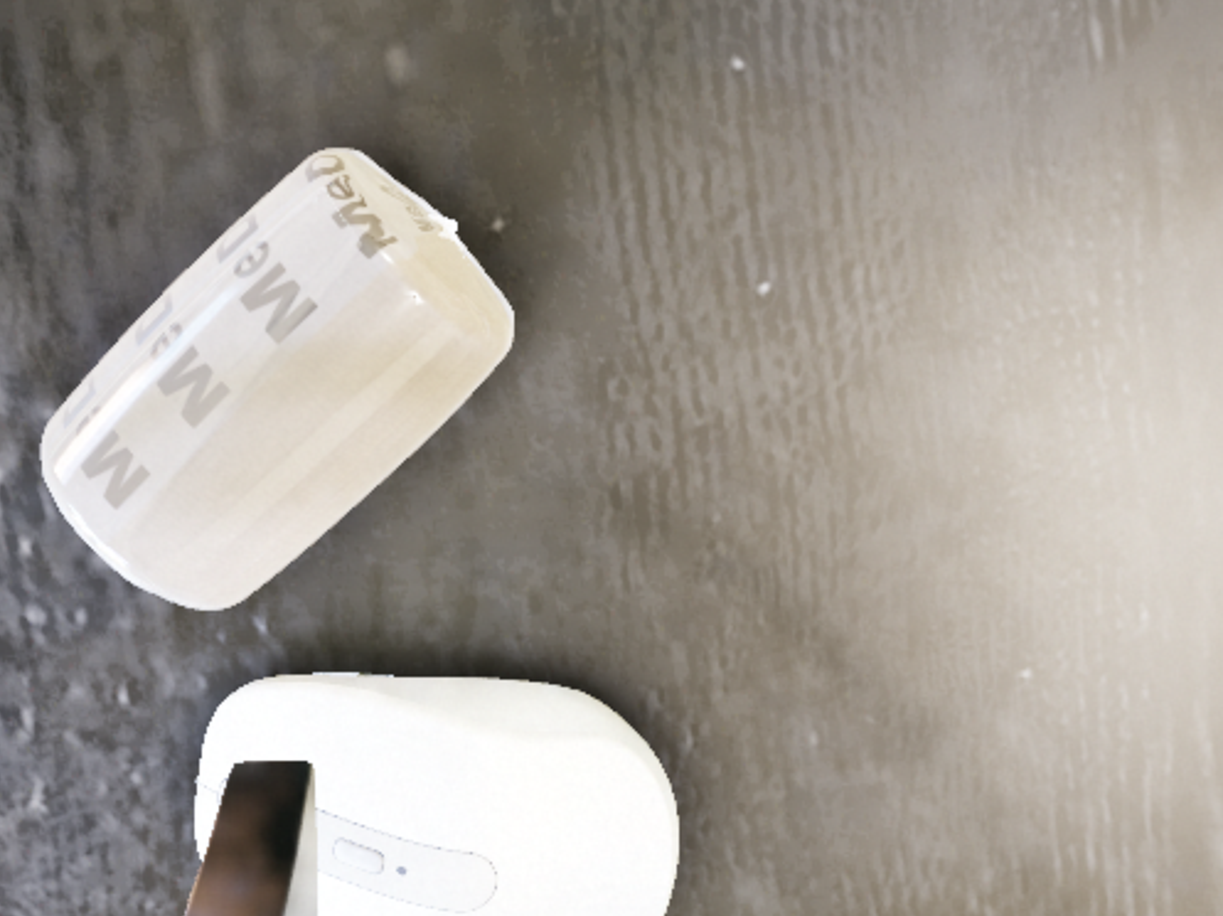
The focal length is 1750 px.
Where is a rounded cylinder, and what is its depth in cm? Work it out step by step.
Pixel: (338, 299)
Edges: (96, 552), (449, 219)
Apparent size = sqrt((449 - 96)^2 + (552 - 219)^2) = 485 px
Physical size ≈ 8.5 cm
Depth = focal length * physical size / apparent size = 1750 * 8.5 / 485 = 30.7 cm
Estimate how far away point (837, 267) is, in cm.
33.3
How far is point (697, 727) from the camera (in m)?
0.360
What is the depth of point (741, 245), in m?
0.333
